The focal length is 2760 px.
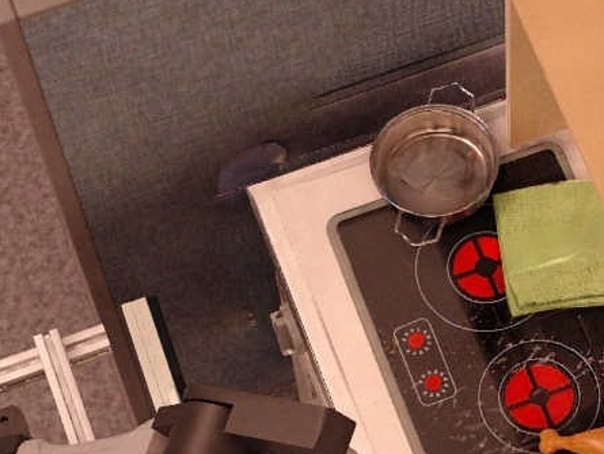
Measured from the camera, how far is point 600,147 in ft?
5.555

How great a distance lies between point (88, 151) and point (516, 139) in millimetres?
341

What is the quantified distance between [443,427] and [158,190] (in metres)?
0.371

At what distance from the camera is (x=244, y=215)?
2410 millimetres

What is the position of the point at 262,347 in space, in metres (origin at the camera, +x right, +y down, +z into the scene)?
(-0.038, 0.117, 2.686)

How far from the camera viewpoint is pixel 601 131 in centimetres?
169.7

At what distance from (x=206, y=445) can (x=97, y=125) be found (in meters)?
0.522

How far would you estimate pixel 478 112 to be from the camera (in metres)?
2.190

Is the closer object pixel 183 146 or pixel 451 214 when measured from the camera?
pixel 451 214

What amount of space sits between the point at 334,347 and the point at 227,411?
1.334ft

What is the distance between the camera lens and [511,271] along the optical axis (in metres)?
2.121

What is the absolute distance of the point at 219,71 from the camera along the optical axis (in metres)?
2.164

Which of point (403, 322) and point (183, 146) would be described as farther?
point (183, 146)

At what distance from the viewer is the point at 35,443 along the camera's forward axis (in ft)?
6.241

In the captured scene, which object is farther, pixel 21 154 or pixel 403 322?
pixel 21 154

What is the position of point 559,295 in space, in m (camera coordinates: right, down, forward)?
(0.197, 0.052, 2.109)

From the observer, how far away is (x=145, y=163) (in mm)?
2259
